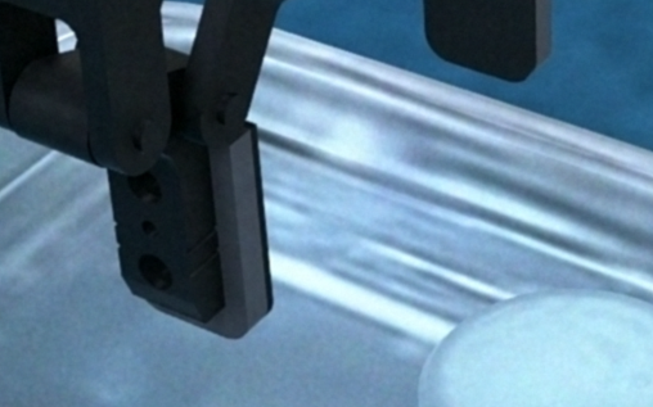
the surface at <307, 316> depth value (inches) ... 21.6
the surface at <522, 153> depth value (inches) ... 22.3
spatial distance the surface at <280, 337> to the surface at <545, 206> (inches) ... 2.6
